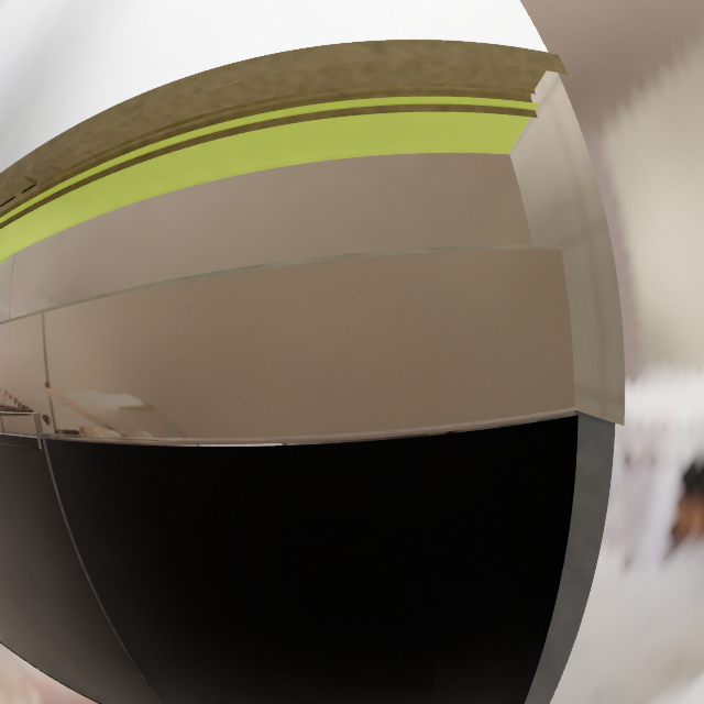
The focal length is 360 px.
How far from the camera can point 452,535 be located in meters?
0.317

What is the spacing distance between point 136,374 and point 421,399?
0.994 feet

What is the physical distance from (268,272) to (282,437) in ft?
0.523

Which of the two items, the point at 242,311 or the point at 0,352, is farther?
the point at 0,352

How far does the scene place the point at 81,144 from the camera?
0.921 ft

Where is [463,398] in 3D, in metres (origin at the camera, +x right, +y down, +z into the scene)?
(0.105, 0.044, 0.323)

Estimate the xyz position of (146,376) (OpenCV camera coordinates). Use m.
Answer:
(-0.222, 0.027, 0.342)

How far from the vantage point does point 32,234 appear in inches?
16.26

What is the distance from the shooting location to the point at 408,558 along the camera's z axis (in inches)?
12.61

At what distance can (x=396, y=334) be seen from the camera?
326 mm

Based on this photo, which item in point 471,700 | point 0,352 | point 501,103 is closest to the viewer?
point 501,103

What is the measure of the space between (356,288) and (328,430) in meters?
0.136

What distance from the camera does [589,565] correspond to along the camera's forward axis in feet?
0.846

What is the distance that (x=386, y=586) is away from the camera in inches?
12.69

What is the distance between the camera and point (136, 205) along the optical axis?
419 millimetres

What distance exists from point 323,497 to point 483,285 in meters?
0.255

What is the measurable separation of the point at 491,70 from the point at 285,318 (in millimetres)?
328

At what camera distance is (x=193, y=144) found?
0.315m

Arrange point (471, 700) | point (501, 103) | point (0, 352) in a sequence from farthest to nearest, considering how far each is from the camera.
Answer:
point (0, 352), point (471, 700), point (501, 103)

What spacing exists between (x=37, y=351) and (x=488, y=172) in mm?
644

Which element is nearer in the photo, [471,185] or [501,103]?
[501,103]

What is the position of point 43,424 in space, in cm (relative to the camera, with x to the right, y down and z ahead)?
(-42.7, 10.0, 35.5)
